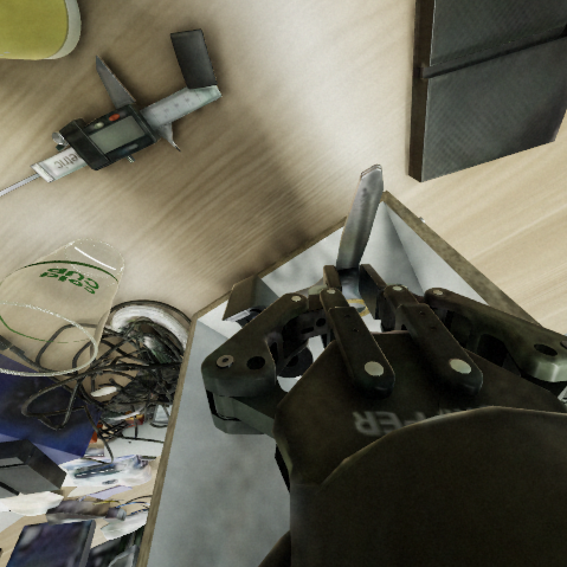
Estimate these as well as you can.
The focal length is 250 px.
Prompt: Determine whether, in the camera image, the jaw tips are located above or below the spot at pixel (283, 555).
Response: above

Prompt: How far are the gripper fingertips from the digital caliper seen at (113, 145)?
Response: 8.7 in

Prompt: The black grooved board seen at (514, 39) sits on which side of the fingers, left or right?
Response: right

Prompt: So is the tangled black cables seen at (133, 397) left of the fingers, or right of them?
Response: left

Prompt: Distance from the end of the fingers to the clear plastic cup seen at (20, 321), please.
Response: 11.8 in

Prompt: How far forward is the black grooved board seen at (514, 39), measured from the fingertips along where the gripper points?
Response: 3.8 in

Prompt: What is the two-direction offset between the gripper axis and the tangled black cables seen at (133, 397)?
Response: left 11.7 in / down 10.7 in

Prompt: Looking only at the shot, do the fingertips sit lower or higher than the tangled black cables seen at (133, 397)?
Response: higher

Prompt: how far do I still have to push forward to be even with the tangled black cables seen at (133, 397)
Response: 5.6 in

